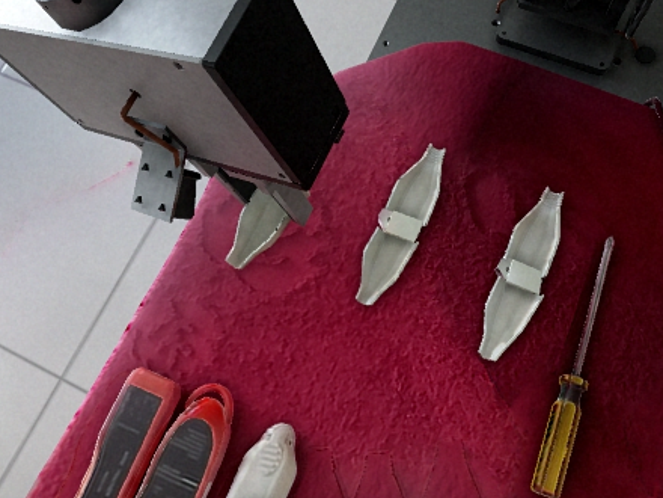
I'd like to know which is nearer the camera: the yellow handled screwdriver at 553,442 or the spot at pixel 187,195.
The spot at pixel 187,195

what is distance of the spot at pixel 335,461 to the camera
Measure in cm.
Approximately 41.0 cm

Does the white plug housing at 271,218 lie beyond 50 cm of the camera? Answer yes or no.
No

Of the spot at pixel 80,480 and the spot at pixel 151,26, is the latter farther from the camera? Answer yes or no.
No

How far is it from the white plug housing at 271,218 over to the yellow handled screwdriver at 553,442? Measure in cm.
Approximately 22.3 cm

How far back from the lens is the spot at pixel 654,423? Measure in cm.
Approximately 40.4 cm

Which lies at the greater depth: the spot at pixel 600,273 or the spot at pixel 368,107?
The spot at pixel 368,107

